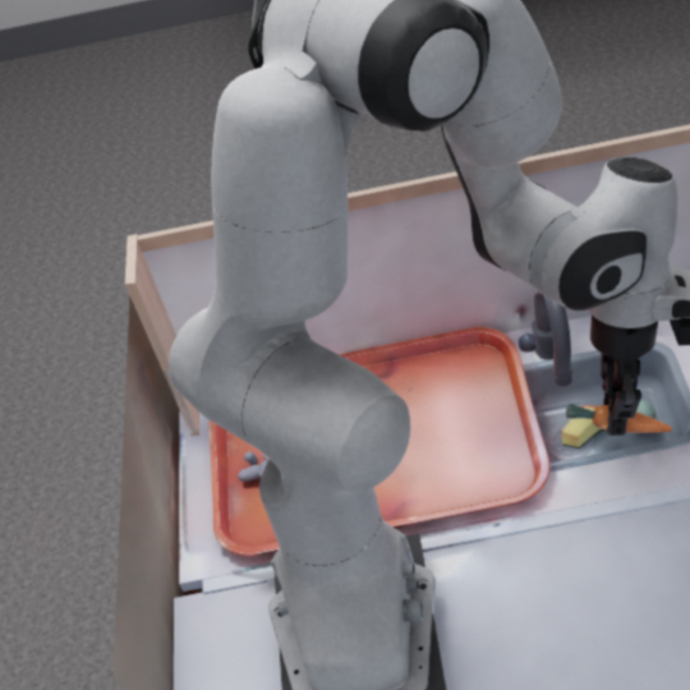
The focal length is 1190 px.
What's the depth to the spot at (x=64, y=576) (m)?
Answer:
Around 2.39 meters.
Distance of the spot at (x=576, y=645) relative to the spot at (x=331, y=284) (m)?
Answer:
Around 0.53 meters.
Tell me the distance from the camera to the spot at (x=576, y=645). Use m.
Answer:
Around 1.26 meters.
Figure out whether the spot at (x=331, y=284) or the spot at (x=598, y=642) is nearer the camera.
Answer:
The spot at (x=331, y=284).
Find the distance between the spot at (x=340, y=198) and the camera. Use m.
Answer:
Around 0.95 meters.
